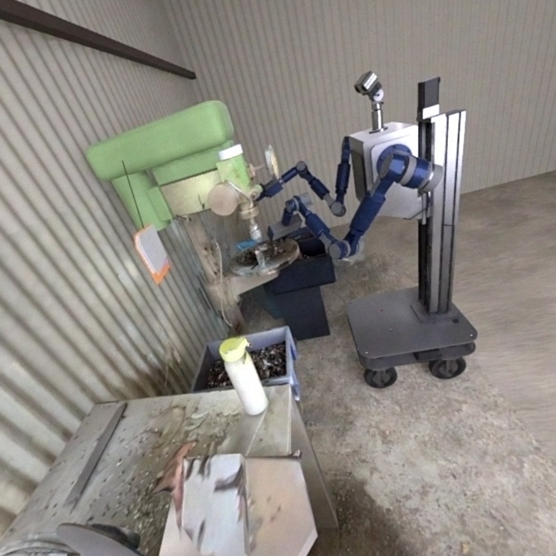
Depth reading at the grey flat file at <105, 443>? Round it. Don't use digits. Seventy-eight centimetres
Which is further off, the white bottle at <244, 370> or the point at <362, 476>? The point at <362, 476>
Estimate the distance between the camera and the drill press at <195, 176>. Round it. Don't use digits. One hundred eighteen centimetres
